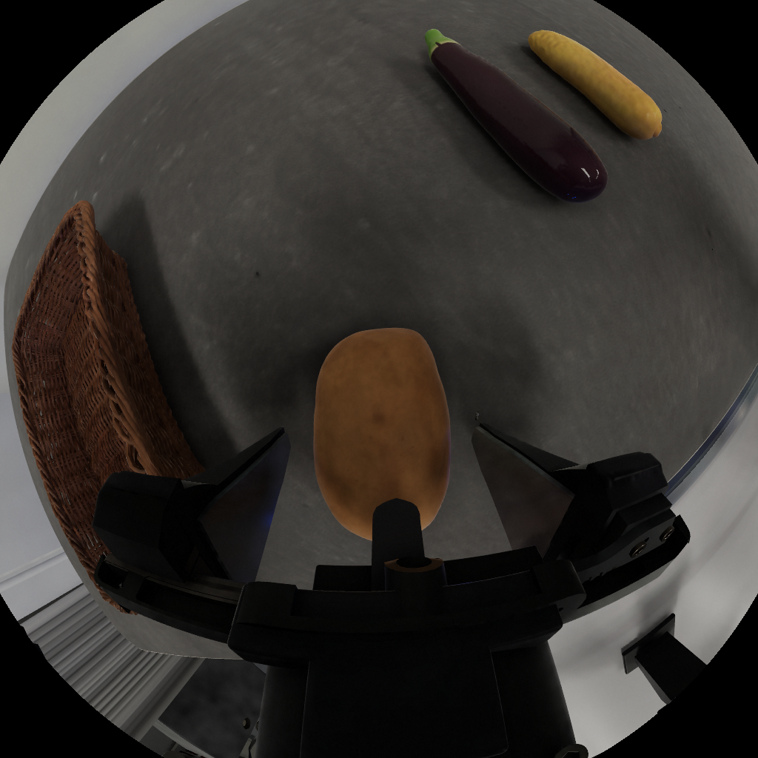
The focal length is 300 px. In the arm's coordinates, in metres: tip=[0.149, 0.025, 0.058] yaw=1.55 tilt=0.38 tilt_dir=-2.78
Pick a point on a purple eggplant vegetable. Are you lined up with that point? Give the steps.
Purple eggplant vegetable: pixel (483, 85)
Spot straight below the gripper: (387, 425)
Offset right in the picture ≈ 0.065 m
Offset up in the picture ≈ 0.193 m
Picture right, in the arm's axes = (cos(yaw), sin(yaw)) = (cos(1.55), sin(1.55)) = (0.021, 1.000)
Picture up, in the arm's axes = (-sin(yaw), cos(yaw)) = (-1.000, 0.021)
Move = offset right × picture right + offset up × picture up = 0.065 × (0.021, 1.000) + 0.193 × (-1.000, 0.021) = (-0.192, 0.069) m
Goal = tip + move = (0.149, 0.025) + (-0.192, 0.069) = (-0.043, 0.094) m
Distance to move = √((-0.192)² + 0.069²) = 0.204 m
Lined up (within 0.02 m)? 0.204 ≥ 0.02, so no
